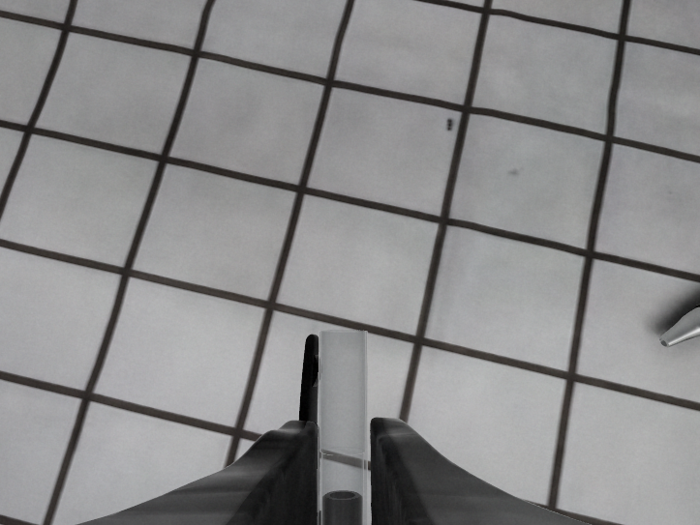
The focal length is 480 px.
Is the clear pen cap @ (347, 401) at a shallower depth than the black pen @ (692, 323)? yep
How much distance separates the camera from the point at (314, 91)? 16.4 cm
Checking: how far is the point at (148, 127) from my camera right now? 16.3 cm
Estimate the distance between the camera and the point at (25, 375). 14.8 cm
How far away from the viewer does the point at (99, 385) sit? 14.8 cm
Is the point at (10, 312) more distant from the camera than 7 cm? yep
